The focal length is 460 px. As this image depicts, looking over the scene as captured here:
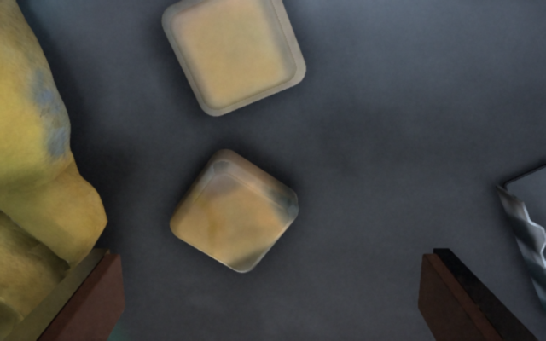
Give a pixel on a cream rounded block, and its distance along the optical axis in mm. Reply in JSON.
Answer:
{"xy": [255, 50], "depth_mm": 127}

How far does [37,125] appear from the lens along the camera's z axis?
0.124 meters

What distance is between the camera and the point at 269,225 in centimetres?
14.8

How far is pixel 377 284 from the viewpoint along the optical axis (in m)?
0.174

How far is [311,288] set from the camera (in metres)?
0.175

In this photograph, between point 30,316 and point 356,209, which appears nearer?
point 30,316

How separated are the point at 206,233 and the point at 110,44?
6.6 cm

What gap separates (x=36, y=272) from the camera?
5.29 inches

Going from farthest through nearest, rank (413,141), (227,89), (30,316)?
(413,141), (227,89), (30,316)

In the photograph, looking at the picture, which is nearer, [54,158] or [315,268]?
[54,158]

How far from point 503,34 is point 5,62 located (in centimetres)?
14.2

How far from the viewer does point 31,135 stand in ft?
0.407

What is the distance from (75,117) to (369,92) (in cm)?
9.5

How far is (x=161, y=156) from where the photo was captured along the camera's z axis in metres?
0.154

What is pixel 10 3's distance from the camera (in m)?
0.126

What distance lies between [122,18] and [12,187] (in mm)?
58

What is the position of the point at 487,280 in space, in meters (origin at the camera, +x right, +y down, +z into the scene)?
(0.081, 0.042, 0.174)

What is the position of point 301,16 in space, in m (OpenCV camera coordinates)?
(0.009, -0.046, 0.137)
